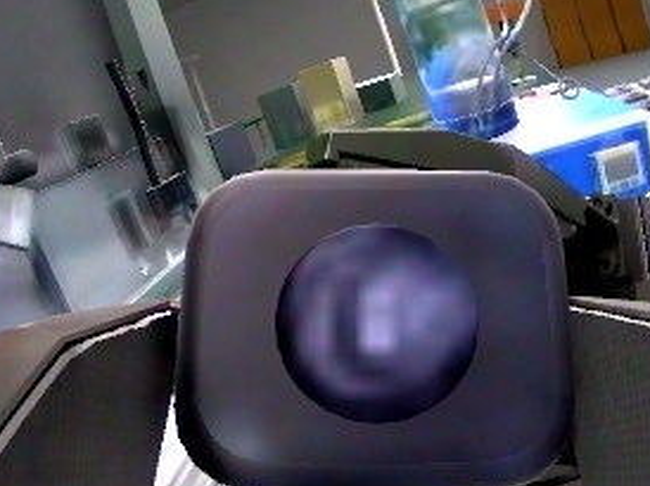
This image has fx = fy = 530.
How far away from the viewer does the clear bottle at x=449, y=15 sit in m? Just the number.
0.404
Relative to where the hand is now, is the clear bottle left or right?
right
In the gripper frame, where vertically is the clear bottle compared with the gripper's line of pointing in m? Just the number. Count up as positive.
0.055
